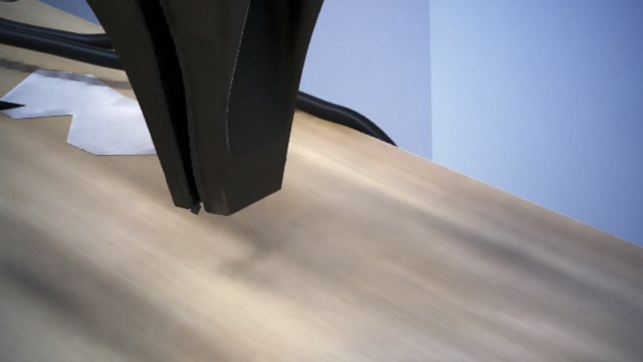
**Please report the distance between the lens and pixel column 490, row 112.
1: 0.6 m 2: 1.0 m 3: 1.9 m 4: 0.3 m**
3: 1.9 m

**Please report the distance between the lens and pixel column 494, row 63.
1: 1.3 m 2: 1.9 m**
2: 1.9 m

**Please report the distance between the lens and pixel column 539, row 283.
1: 0.2 m 2: 0.1 m 3: 0.4 m**
3: 0.4 m

